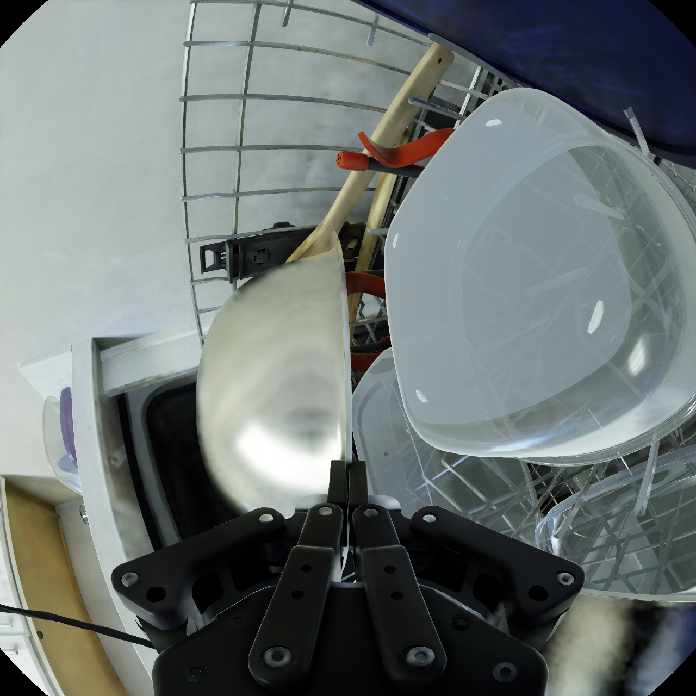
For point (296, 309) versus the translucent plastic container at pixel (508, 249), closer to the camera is the translucent plastic container at pixel (508, 249).
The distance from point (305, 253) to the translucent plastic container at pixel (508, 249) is 22 cm.
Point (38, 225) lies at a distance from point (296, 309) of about 34 cm.
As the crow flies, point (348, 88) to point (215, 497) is 101 cm.
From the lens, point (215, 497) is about 82 cm away.
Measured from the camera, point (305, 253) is 28 cm away.
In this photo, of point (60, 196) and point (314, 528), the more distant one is point (60, 196).
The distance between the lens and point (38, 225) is 22 cm.
